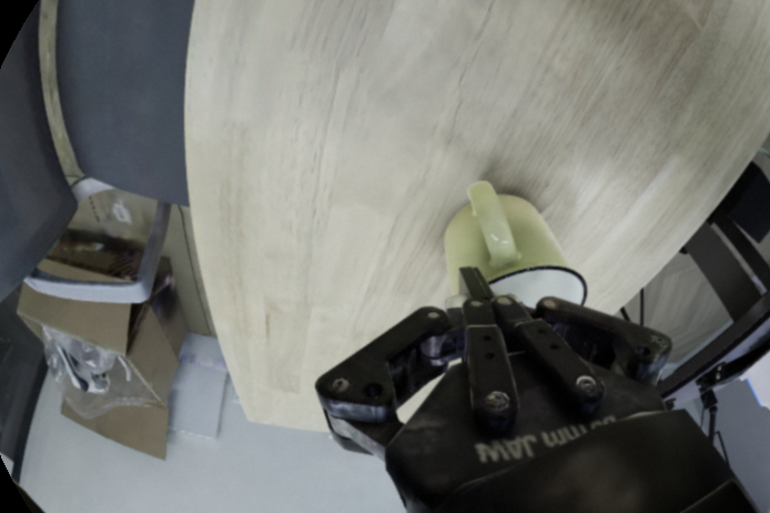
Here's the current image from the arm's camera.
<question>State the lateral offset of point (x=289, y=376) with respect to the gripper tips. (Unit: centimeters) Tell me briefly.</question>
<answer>Should be 22 centimetres to the left.</answer>
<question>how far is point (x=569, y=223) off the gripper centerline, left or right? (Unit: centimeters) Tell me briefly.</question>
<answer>For point (x=569, y=223): 11 centimetres to the right.</answer>
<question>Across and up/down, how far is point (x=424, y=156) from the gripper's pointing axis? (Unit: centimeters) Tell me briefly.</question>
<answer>Move 2 centimetres to the left and 6 centimetres up.</answer>
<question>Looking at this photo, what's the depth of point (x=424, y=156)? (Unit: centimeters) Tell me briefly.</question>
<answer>Close to 21 centimetres.</answer>
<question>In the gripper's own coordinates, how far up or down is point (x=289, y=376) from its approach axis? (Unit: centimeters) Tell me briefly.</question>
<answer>I'd say 25 centimetres down.</answer>
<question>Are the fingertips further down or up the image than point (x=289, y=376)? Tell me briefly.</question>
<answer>The fingertips are further up in the image.</answer>
